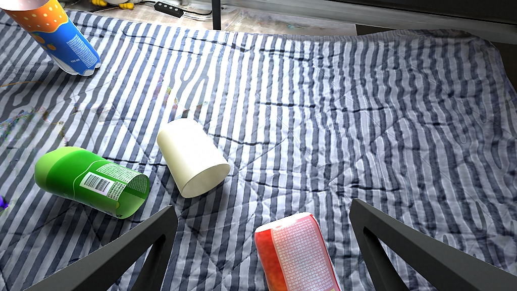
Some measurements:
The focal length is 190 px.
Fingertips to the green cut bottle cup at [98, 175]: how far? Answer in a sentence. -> From the fingertips, the distance to the green cut bottle cup at [98, 175] comes to 23.9 cm.
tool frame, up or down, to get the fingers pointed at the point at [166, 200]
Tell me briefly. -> It's down.
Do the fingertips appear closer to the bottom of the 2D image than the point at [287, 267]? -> Nope.
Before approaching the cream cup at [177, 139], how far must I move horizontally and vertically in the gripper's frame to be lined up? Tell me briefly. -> Move 10.8 cm to the left and 2.7 cm down.
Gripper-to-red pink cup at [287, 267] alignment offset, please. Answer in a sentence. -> Along its own axes, the gripper should go toward the red pink cup at [287, 267] by 2.7 cm to the right and 11.5 cm down.
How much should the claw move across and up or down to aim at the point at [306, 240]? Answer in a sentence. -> Centering the claw on the point at [306, 240] means moving it 4.8 cm to the right and 9.9 cm down.
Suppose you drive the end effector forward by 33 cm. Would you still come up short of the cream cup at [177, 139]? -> nope
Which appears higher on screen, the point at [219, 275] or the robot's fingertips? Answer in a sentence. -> In the 2D image, the robot's fingertips appear higher than the point at [219, 275].
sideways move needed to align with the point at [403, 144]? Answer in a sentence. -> Lining my fingers up with the point at [403, 144] takes a sideways move of 24.8 cm to the right.
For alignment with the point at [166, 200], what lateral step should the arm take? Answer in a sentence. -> The arm's lateral step to align the jaws with the point at [166, 200] is 13.8 cm to the left.
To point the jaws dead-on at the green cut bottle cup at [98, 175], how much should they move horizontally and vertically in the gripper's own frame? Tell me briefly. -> Go 20.0 cm to the left and 6.0 cm down.
